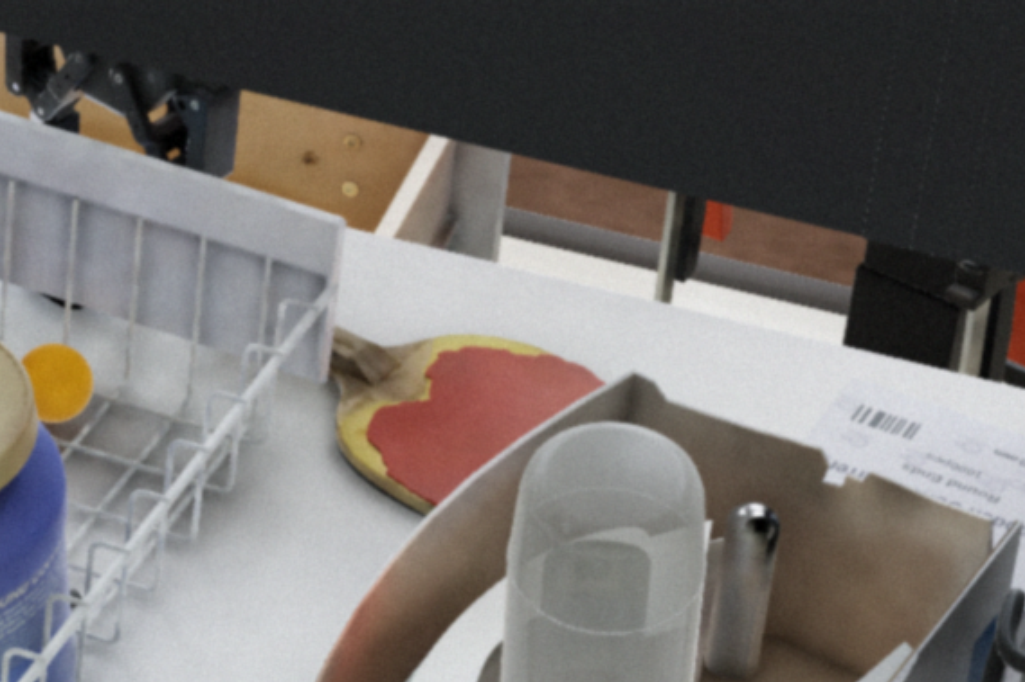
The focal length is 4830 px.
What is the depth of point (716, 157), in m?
1.771
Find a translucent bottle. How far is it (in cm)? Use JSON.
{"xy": [636, 555], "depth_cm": 200.5}
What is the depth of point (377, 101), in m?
1.799
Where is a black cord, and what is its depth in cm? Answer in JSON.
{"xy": [1024, 663], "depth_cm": 202.5}
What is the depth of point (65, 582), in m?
2.220
